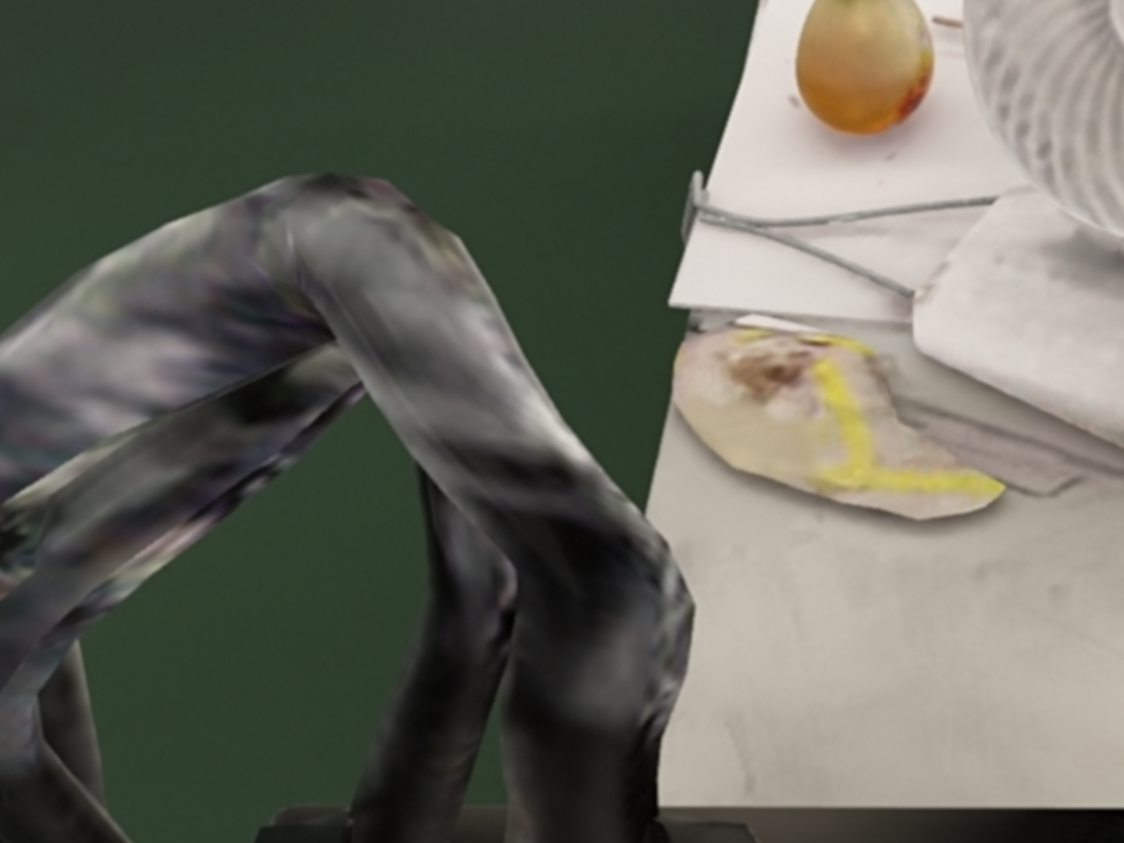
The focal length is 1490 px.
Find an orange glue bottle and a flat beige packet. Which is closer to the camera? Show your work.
Orange glue bottle: pixel (848, 48), depth ≈ 65.2 cm
Flat beige packet: pixel (770, 427), depth ≈ 54.6 cm
Compare the depths: 54.6 < 65.2
Answer: flat beige packet
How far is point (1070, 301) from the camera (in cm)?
53.3
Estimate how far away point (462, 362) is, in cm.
15.7
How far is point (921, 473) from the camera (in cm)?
51.5
